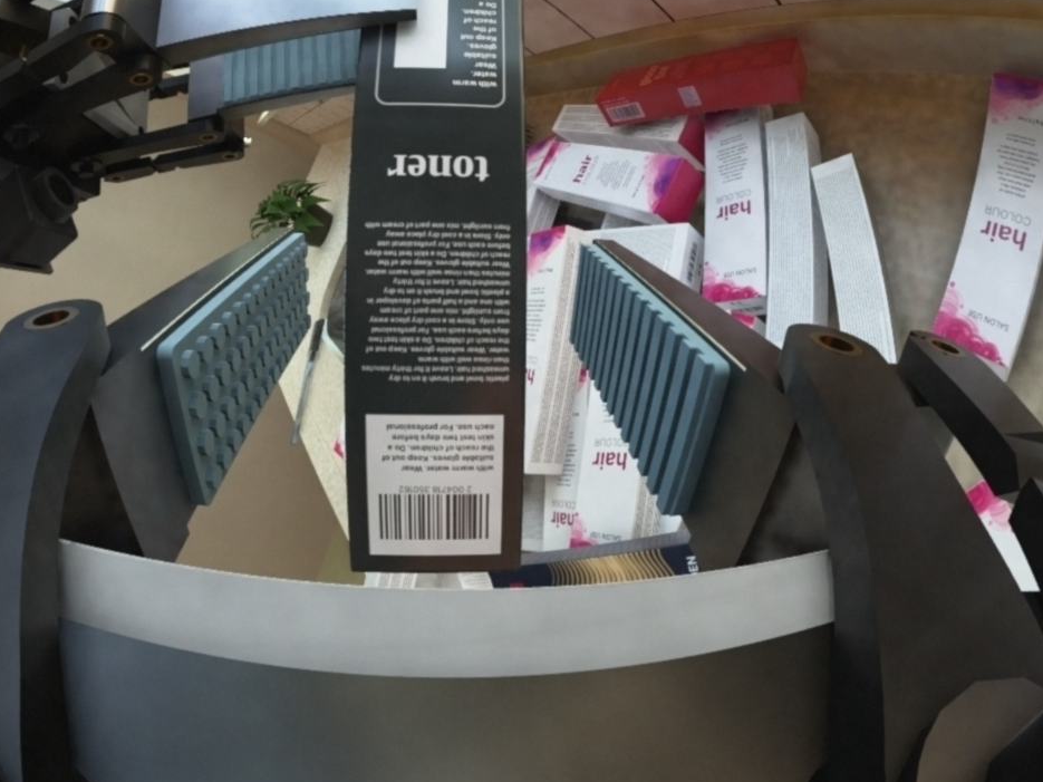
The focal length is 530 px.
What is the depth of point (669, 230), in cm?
32.5
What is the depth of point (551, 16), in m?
0.438
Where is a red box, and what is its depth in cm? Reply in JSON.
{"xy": [663, 84], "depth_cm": 32.8}
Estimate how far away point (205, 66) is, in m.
0.138
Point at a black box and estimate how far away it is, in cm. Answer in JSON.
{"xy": [437, 511], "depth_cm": 11.4}
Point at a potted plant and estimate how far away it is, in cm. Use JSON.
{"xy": [310, 216], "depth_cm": 111.9}
